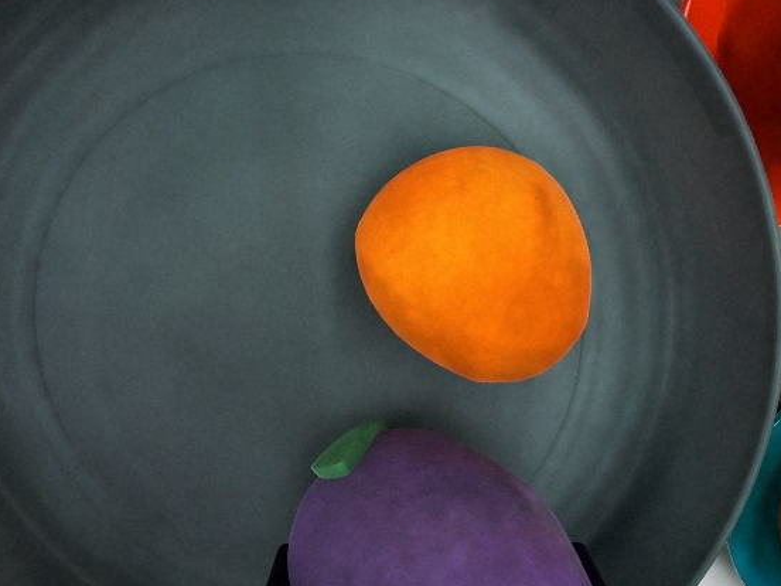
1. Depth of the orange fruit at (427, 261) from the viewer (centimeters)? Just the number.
9.5
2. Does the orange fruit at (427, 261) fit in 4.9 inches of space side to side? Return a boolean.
True
